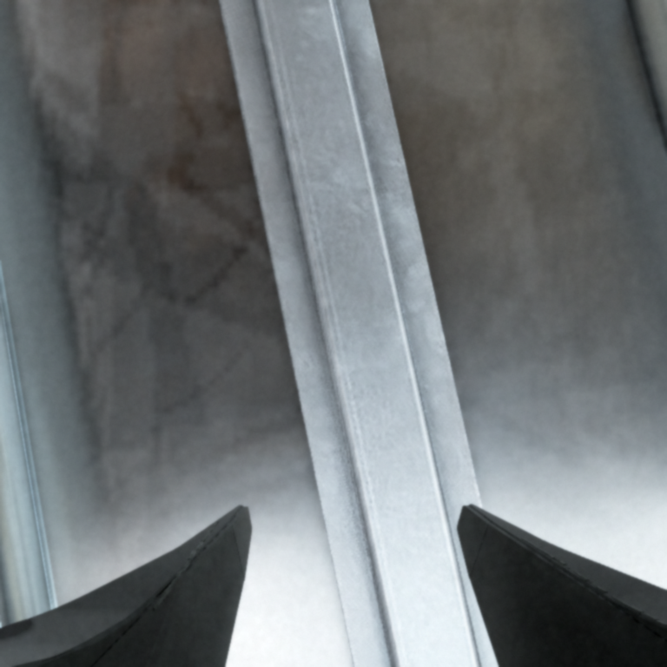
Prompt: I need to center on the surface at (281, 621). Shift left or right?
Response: left

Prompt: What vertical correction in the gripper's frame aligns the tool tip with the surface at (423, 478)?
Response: down 7.4cm

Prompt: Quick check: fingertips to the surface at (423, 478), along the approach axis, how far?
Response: around 6.7cm

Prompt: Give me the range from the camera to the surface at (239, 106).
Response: around 23.5cm

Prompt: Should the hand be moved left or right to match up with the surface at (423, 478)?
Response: right

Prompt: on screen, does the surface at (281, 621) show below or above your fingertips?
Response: below

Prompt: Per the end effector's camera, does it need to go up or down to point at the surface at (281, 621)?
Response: down

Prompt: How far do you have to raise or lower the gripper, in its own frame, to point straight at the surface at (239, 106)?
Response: up 8.8cm

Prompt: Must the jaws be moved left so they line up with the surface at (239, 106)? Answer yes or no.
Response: yes

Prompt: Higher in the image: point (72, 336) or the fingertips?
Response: point (72, 336)

